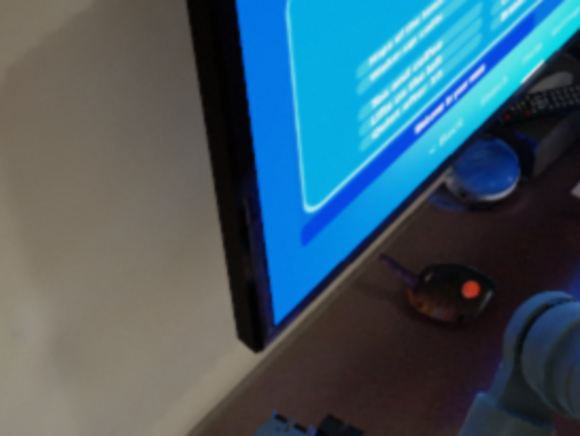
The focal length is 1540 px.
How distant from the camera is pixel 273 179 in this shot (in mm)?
1596

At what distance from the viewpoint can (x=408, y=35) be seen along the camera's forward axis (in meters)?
1.68

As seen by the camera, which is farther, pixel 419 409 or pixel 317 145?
pixel 419 409

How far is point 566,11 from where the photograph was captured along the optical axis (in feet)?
6.51

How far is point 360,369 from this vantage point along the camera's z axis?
2043 millimetres

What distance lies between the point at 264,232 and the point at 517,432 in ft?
1.22

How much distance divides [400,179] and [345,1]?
34.4 centimetres

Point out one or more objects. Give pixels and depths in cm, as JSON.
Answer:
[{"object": "dark gadget", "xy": [464, 296], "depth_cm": 206.1}]

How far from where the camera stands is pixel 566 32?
201.8 centimetres

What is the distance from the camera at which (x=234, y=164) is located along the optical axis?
1.52m

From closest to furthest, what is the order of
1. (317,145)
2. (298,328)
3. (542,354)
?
(542,354), (317,145), (298,328)

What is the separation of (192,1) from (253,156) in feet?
0.70

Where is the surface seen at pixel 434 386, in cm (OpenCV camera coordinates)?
(18.9, 22.0, 201.6)

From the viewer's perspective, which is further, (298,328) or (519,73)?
(298,328)

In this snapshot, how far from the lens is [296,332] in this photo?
209.0 centimetres

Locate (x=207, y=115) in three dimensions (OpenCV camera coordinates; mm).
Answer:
(-79, -98, 1492)

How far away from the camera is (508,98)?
6.450 ft

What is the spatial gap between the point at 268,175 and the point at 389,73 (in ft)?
0.66
